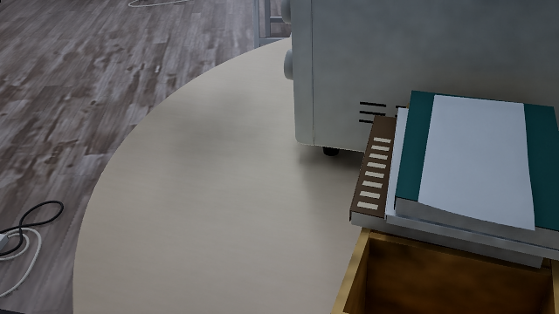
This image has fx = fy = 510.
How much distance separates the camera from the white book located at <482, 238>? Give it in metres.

0.297

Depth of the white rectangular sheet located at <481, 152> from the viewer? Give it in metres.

0.338

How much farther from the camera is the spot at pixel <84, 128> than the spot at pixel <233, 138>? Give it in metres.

1.587

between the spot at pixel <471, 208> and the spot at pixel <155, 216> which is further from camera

spot at pixel <155, 216>

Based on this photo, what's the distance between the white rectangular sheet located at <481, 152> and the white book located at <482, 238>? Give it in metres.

0.067

